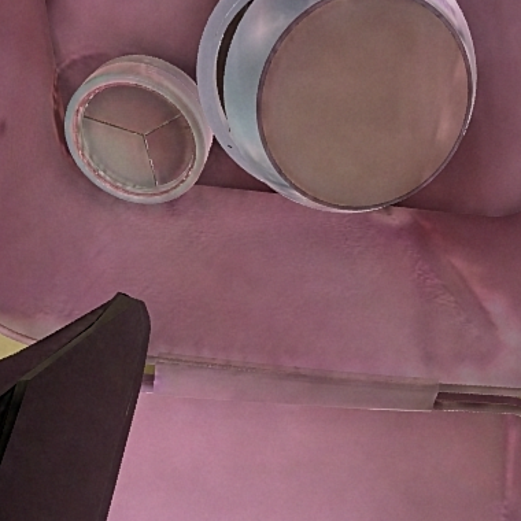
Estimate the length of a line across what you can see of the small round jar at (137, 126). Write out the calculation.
Real size ≈ 4.7 cm
Edge pixels: (89, 78), (194, 183)
Size in the image = √((194 − 89)² + (183 − 78)²) = 148 px
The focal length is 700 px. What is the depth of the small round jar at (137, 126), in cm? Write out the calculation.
Distance from the camera = focal length × real size / size in the image = 700 × 4.7 / 148 = 22.2 cm
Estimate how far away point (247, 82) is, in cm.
18.8
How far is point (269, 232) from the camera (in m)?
0.252
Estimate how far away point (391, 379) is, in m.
0.200
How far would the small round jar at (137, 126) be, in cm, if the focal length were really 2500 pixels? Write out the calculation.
Distance from the camera = focal length × real size / size in the image = 2500 × 4.7 / 148 = 79.4 cm
